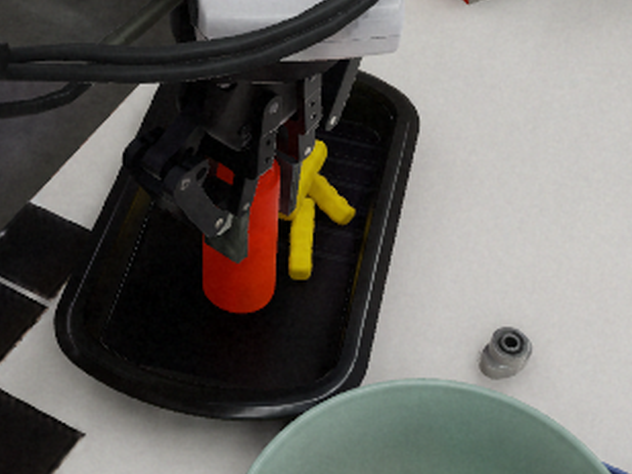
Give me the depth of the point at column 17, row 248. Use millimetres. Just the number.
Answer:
612
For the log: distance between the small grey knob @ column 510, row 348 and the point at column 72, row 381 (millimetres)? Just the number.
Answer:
220
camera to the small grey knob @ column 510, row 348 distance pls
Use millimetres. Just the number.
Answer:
576
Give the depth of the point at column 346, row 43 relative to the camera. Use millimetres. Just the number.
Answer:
335
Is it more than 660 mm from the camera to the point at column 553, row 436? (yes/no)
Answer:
no
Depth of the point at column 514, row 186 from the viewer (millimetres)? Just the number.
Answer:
671
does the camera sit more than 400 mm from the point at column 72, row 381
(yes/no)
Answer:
yes
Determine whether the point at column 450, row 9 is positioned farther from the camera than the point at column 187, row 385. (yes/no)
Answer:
yes
